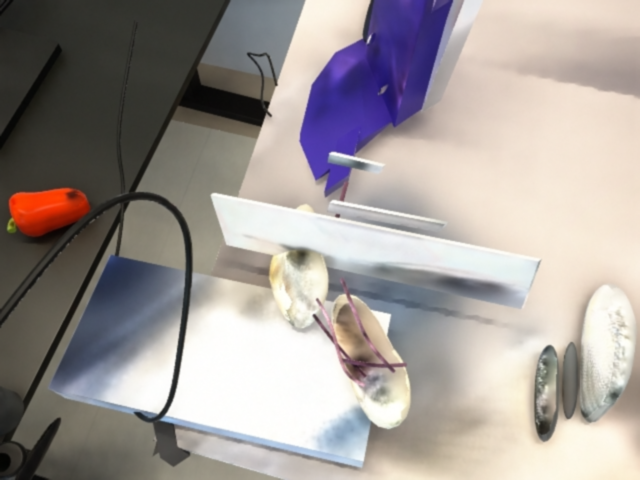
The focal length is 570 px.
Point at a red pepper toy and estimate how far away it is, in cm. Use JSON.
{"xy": [38, 217], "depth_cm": 57.6}
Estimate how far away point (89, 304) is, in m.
0.437
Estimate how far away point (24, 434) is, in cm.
120.2
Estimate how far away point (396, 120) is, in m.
0.522
